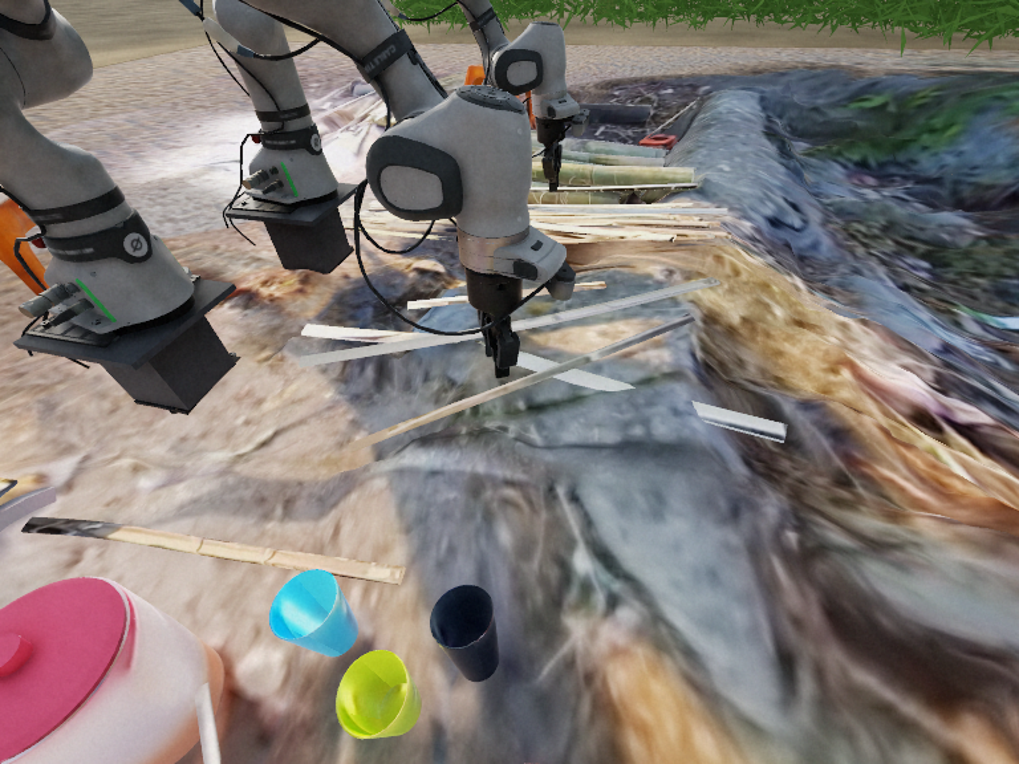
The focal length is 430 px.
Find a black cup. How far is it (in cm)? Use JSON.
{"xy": [461, 630], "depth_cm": 51.9}
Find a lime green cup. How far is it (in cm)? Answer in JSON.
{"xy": [394, 708], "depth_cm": 48.3}
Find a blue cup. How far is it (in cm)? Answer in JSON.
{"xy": [331, 617], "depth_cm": 46.3}
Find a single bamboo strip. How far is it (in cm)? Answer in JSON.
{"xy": [528, 321], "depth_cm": 85.4}
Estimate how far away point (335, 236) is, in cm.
116.5
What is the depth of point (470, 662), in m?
0.459
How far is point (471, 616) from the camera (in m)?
0.518
